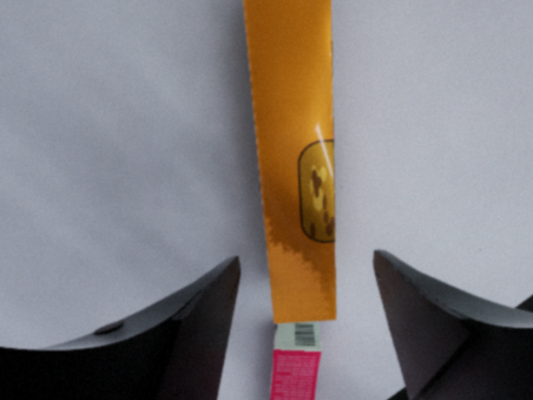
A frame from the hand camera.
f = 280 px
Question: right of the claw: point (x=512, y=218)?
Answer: yes

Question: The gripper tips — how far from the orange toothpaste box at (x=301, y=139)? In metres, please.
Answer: Right now, the orange toothpaste box at (x=301, y=139) is 0.06 metres from the gripper tips.

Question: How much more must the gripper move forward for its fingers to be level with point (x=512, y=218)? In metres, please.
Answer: The fingertips would draw level with point (x=512, y=218) after a forward move of 0.05 metres.

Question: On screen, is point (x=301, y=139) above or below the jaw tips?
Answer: In the image, point (x=301, y=139) is above the jaw tips.

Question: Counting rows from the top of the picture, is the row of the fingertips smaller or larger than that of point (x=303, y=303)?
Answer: The row number is smaller for the fingertips.

